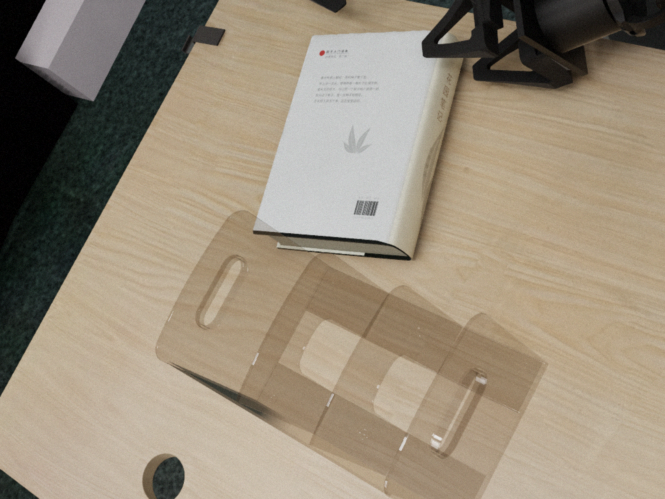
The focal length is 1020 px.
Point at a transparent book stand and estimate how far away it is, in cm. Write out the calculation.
Pixel: (269, 359)
Opposite edges: (187, 279), (509, 442)
Size in pixels = √((509 − 187)² + (442 − 279)²) = 361 px
Physical size ≈ 28.2 cm
Depth = focal length × physical size / size in pixels = 1020 × 28.2 / 361 = 79.7 cm
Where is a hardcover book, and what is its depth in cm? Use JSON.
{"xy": [360, 203], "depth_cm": 89.8}
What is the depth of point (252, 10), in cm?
111.9
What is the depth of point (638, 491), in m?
0.73
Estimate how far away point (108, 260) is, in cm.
108.4
